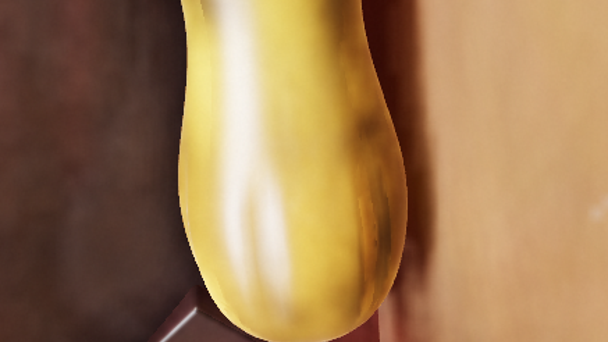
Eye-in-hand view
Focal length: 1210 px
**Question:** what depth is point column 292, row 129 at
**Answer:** 9.4 cm.

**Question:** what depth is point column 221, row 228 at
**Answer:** 9.9 cm.

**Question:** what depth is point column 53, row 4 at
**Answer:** 10.1 cm.

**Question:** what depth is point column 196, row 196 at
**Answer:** 10.0 cm.

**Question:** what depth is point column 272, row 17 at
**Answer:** 9.1 cm.

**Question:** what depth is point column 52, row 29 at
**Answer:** 10.1 cm.

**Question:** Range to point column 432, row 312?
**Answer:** Roughly 11.4 cm.

